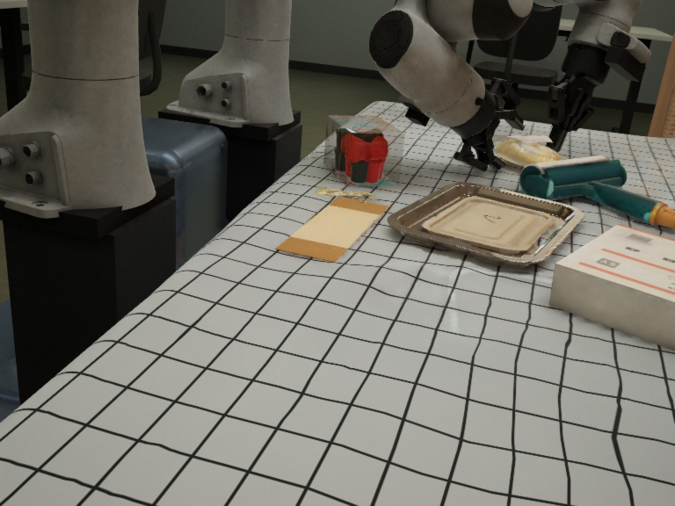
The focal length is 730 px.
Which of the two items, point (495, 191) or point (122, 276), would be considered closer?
point (122, 276)

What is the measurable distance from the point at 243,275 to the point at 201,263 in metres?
0.04

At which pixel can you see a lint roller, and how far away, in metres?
(541, 178), 1.000 metres

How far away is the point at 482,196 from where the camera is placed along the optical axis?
1002mm

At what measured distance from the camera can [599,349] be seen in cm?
63.1

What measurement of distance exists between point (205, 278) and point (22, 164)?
26.9 centimetres

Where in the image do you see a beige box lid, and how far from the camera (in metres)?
[460,223], 0.875 metres

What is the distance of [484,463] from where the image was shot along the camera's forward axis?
1.547 ft

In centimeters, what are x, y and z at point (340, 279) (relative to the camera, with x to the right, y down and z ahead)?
(0.3, 2.6, 70.2)

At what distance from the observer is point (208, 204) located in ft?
3.66

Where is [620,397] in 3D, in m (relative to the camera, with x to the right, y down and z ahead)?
(0.219, 0.112, 0.561)

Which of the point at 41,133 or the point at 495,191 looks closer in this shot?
the point at 41,133

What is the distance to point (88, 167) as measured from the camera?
0.77 m

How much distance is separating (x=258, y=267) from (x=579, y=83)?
0.74m

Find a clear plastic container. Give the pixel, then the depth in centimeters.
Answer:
[373, 152], 99.6 centimeters

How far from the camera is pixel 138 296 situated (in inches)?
33.55

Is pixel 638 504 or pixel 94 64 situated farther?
pixel 94 64

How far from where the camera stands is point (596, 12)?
46.01 inches

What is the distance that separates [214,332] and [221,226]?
606 mm

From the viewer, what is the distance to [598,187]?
101.4cm
